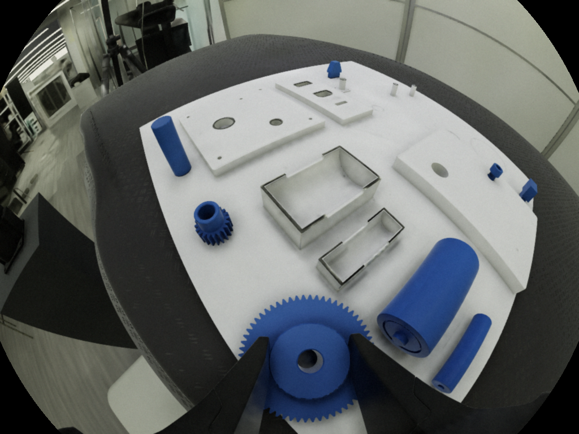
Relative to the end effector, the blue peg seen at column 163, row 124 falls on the left.
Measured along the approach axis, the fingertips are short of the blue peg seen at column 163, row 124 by 61 mm.
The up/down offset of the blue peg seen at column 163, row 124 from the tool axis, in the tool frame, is 105 mm up.
